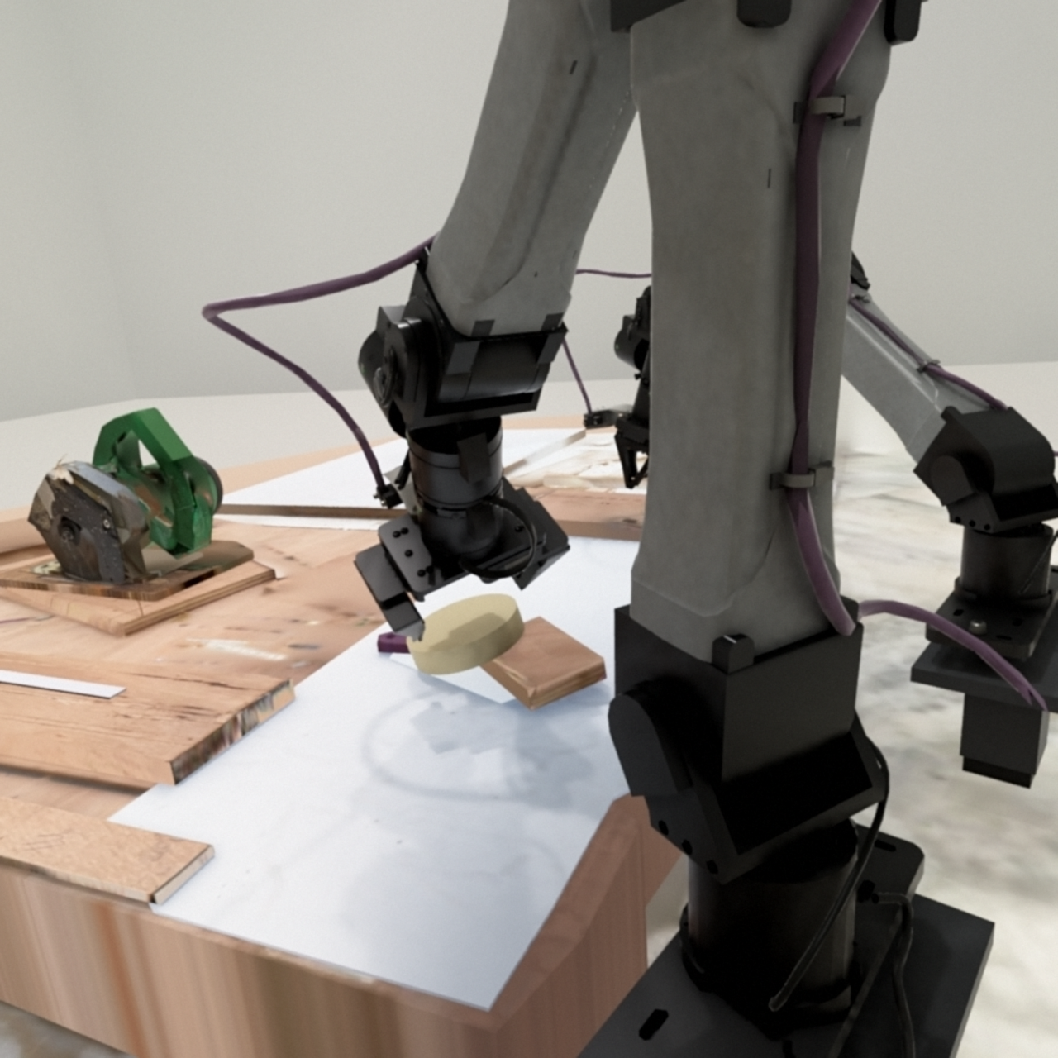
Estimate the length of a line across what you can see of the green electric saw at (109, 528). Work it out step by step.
True span ≈ 18.0 cm
Edge pixels: (79, 461), (141, 600)
Apparent span = √((141 - 79)² + (600 - 461)²) = 152 px
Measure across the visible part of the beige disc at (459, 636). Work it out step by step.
True span ≈ 9.7 cm
Edge pixels: (411, 656), (520, 612)
Apparent span = √((520 - 411)² + (656 - 612)²) = 118 px
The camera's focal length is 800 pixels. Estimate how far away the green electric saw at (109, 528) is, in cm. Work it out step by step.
Depth = focal length × true span / apparent span = 800 × 18.0 / 152 = 94.7 cm
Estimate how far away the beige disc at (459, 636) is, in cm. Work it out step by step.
Depth = focal length × true span / apparent span = 800 × 9.7 / 118 = 65.8 cm
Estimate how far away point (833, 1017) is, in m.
0.29
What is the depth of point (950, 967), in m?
0.34
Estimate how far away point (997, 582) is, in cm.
62.9
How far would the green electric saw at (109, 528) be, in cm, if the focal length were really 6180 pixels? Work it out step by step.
Depth = focal length × true span / apparent span = 6180 × 18.0 / 152 = 731.8 cm
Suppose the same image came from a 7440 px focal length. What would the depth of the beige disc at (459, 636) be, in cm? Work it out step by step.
Depth = focal length × true span / apparent span = 7440 × 9.7 / 118 = 611.6 cm
